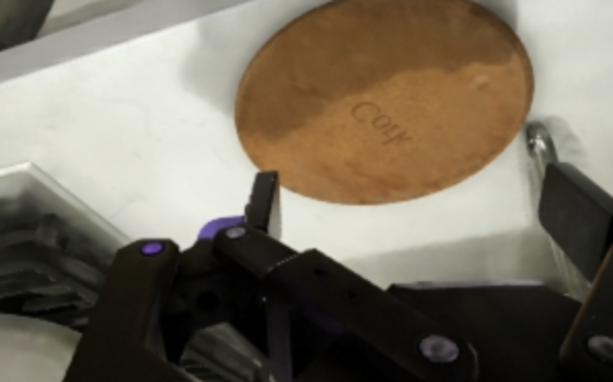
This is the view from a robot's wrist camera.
> In this picture, how far from the camera is the point at [256, 348]?
It's 4.5 in away.
> In this picture, how far from the camera is the round trivet at [369, 134]?
It's 12.4 in away.
> In this picture, how far from the camera is the point at [387, 233]?
It's 17.2 in away.
> In this picture, how far from the camera is the point at [566, 370]?
It's 3.0 in away.
> In this picture, how far from the camera is the point at [605, 241]?
It's 4.9 in away.
> In this picture, how far from the camera is the point at [56, 66]?
It's 10.8 in away.
> what is the distance from camera to the point at [223, 356] minus the distance to the point at [54, 202]
About 8.9 in further away.
> Please give distance of the round trivet at [369, 134] from the point at [605, 241].
Estimated: 7.8 in.
